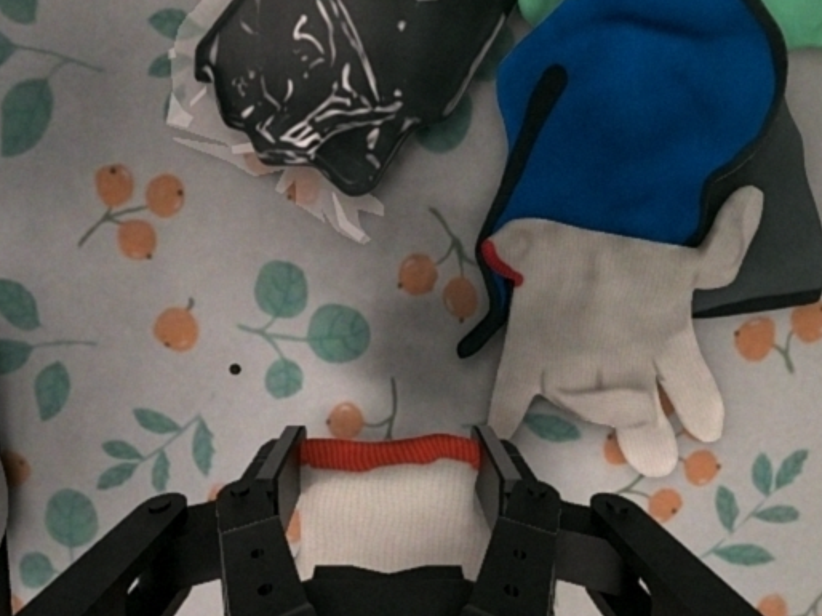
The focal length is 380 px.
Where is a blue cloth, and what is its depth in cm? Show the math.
Location: (709, 76)
Endpoints: (497, 69), (696, 246)
Size in pixels = sqrt((696 - 497)**2 + (246 - 69)**2) = 266 px
Actual size ~ 13.0 cm
Depth = focal length * actual size / size in pixels = 380 * 13.0 / 266 = 18.6 cm
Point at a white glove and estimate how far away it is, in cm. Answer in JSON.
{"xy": [606, 365], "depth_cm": 19.6}
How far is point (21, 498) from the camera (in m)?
0.218
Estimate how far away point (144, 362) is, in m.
0.209
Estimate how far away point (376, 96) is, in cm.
18.0
